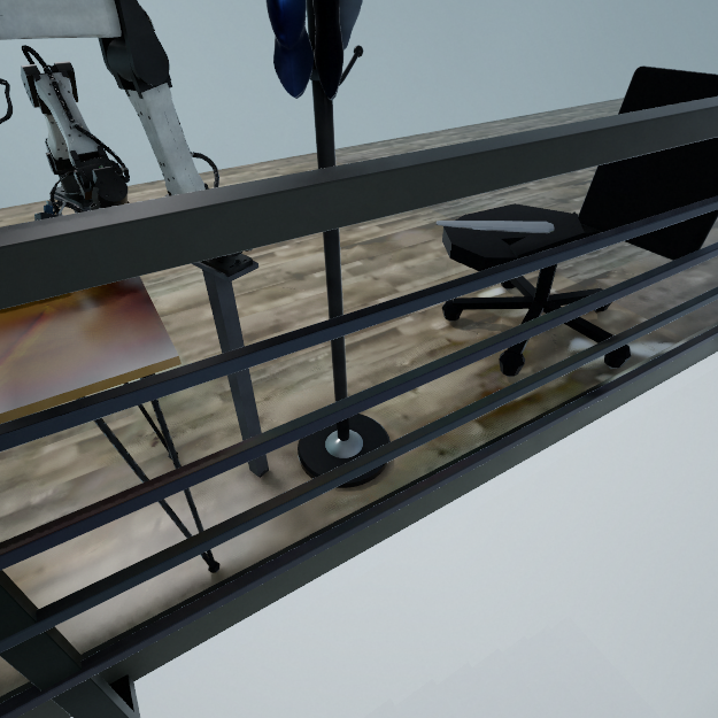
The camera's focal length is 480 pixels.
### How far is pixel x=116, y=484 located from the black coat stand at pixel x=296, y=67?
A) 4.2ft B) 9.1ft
A

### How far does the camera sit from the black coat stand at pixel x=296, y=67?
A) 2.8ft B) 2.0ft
A

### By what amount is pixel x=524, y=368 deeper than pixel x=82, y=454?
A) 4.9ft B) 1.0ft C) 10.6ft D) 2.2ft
B

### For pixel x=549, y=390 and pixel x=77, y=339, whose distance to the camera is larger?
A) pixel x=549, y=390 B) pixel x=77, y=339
A

